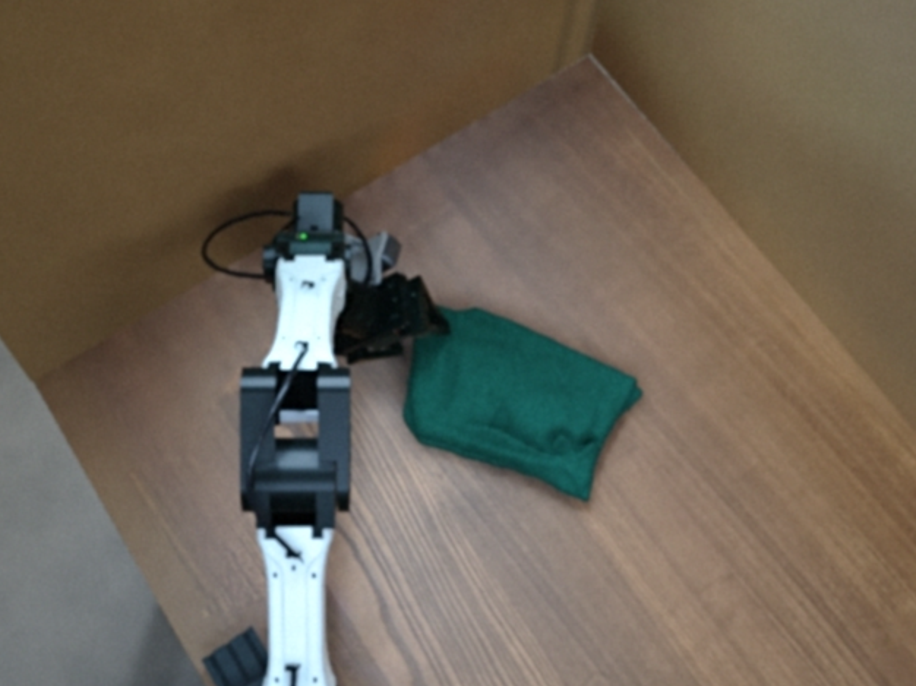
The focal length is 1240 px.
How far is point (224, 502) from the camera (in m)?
1.364
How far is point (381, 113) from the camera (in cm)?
143.2
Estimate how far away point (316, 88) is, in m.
1.304
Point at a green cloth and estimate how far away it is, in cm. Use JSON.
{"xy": [531, 383], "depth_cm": 138.2}
